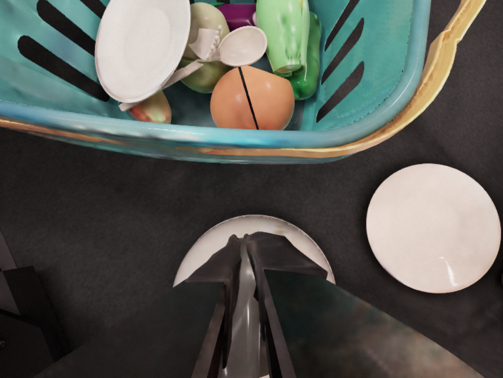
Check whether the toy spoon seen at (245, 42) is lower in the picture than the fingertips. No.
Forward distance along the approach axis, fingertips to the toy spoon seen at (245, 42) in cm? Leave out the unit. 16.0
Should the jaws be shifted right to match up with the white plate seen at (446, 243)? Yes.
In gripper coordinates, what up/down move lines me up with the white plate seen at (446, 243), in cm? 7.4 down
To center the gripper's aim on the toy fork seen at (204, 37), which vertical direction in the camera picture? up
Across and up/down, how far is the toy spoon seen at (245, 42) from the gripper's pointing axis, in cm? 0.2 to the left and 6.8 up
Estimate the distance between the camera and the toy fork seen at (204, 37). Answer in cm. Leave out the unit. 19.9
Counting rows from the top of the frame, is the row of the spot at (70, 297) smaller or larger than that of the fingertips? Larger.
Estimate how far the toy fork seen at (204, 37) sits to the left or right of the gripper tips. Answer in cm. 3.0 to the left
